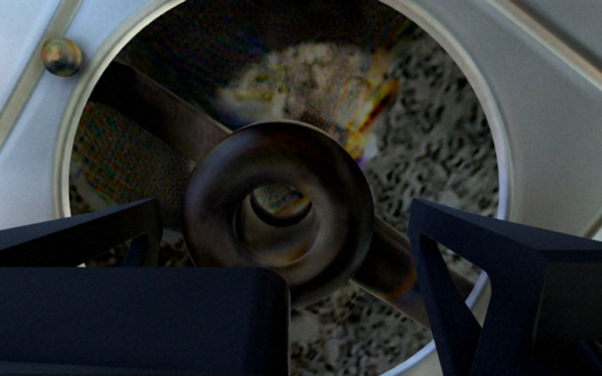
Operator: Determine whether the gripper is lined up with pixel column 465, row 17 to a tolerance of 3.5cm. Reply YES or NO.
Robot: NO.
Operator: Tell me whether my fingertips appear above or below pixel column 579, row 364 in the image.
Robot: The fingertips appear above pixel column 579, row 364 in the image.
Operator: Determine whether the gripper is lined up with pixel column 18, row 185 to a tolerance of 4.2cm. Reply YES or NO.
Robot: NO.
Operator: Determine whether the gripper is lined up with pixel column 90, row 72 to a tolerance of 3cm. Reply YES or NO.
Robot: NO.
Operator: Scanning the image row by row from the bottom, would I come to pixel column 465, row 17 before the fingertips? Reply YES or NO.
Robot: NO.
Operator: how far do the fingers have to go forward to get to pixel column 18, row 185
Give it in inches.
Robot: Approx. 0.2in.
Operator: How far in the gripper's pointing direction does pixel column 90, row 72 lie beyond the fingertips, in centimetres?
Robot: Close to 1.6cm.
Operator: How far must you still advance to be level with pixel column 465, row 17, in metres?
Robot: 0.020m.
